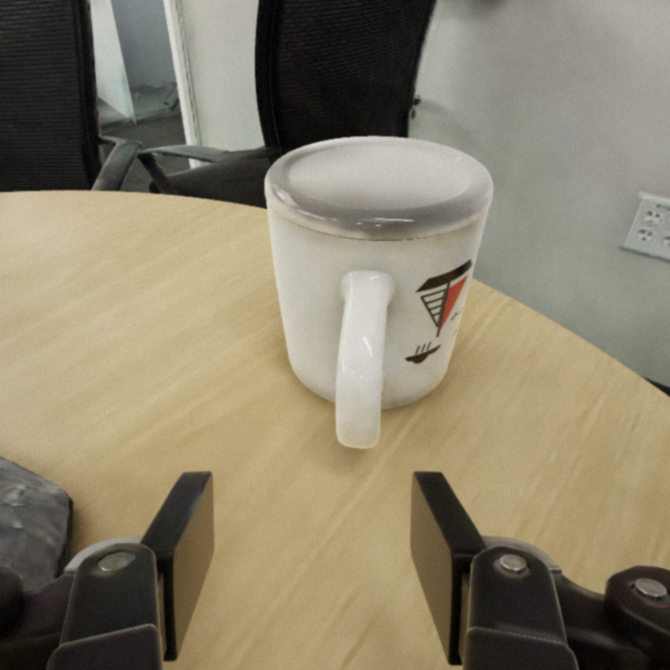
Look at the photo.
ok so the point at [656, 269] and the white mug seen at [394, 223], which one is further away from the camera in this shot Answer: the point at [656, 269]
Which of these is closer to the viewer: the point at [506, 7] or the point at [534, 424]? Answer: the point at [534, 424]
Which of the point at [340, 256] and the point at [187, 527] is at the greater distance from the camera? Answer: the point at [340, 256]
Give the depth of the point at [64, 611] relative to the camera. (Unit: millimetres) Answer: 77 millimetres
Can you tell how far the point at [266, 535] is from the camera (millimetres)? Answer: 201 millimetres
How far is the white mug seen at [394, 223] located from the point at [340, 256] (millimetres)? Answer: 25 millimetres
